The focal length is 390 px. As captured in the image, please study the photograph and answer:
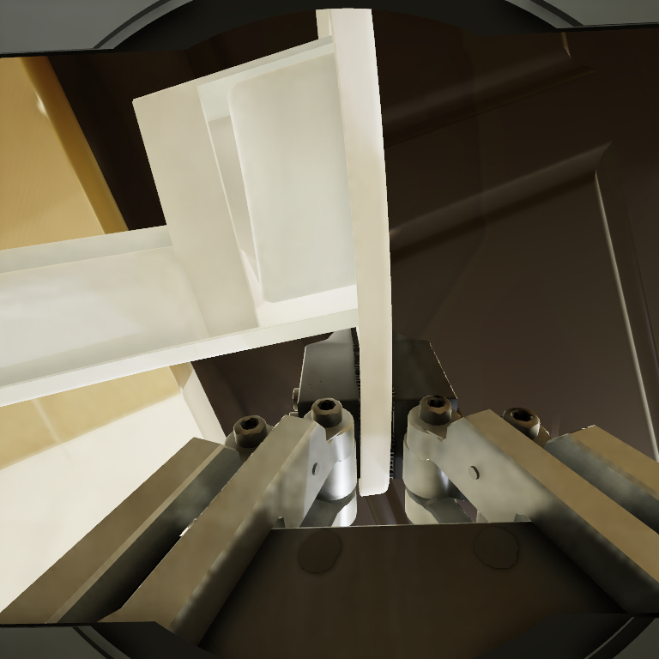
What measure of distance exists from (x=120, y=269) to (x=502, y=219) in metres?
0.573

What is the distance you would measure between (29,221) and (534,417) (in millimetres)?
438

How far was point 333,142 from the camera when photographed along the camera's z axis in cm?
8.9

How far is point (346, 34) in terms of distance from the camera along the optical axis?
57 mm

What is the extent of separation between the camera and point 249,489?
46mm

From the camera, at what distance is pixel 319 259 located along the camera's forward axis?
0.097 meters

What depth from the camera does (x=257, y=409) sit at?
1.731ft

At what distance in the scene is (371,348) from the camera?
2.80 inches

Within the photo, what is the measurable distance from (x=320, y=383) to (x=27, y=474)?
0.441 metres

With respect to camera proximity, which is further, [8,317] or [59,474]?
[59,474]

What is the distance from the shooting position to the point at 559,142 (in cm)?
57.2

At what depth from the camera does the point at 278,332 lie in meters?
0.096

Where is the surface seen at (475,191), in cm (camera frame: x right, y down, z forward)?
(20.6, -19.3, 55.4)

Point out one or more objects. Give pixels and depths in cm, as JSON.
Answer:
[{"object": "white detergent drawer", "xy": [232, 196], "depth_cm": 14.0}]

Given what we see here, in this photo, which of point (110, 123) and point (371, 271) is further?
point (110, 123)

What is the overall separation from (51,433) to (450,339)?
0.494 m

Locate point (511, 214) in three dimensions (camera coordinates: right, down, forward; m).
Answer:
(0.264, -0.167, 0.571)

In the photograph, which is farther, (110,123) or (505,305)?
(505,305)
